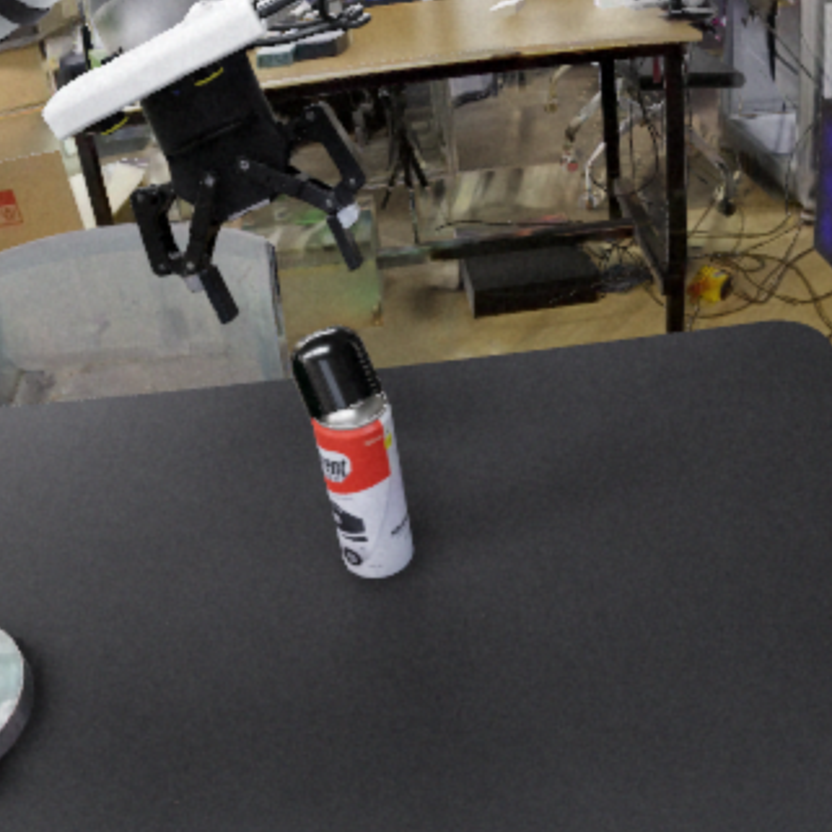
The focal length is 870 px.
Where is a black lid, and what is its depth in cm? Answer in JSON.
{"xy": [333, 353], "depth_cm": 55.4}
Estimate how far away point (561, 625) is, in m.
0.553
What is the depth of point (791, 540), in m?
0.579
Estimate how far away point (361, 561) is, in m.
0.609
